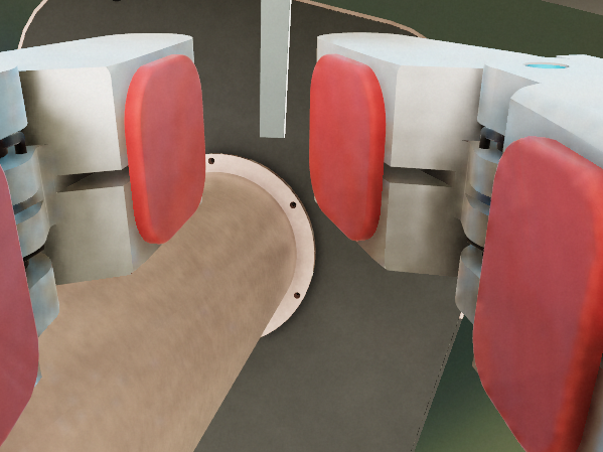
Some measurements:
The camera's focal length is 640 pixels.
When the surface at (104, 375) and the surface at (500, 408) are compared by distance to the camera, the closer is the surface at (500, 408).
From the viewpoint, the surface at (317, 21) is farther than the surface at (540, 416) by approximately 53 centimetres.
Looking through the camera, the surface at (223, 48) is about 60 centimetres away.
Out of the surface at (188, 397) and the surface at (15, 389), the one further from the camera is the surface at (188, 397).
